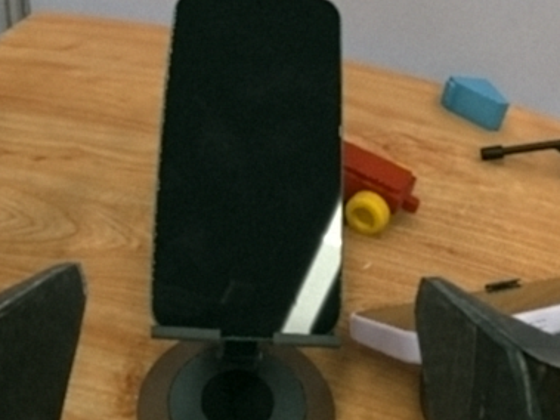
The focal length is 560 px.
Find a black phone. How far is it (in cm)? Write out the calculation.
Position in the image: (248, 249)
Endpoints: (156, 164), (342, 164)
Size in the image = 342 − 156 = 186 px
True size ≈ 7.1 cm
Depth = focal length × true size / size in the image = 560 × 7.1 / 186 = 21.4 cm
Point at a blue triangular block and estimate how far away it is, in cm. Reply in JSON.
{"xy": [479, 104], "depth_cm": 48.1}
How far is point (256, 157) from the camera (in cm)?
20.8
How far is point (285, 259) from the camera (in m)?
0.20
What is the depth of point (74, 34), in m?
0.53
